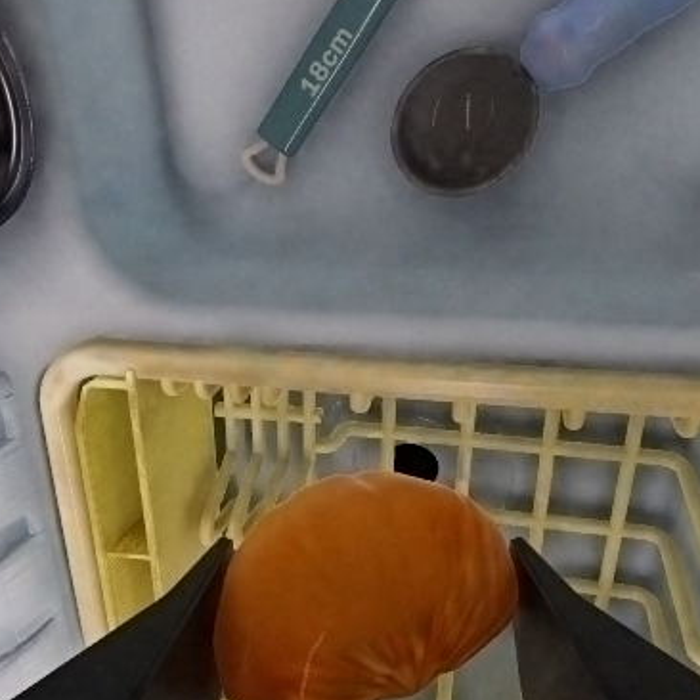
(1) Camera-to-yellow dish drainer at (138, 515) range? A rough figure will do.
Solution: 23 cm
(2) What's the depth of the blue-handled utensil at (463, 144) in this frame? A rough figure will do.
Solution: 22 cm
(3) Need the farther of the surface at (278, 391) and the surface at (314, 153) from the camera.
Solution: The surface at (314, 153)
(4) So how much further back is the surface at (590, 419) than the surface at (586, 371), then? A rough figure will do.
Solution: 7 cm
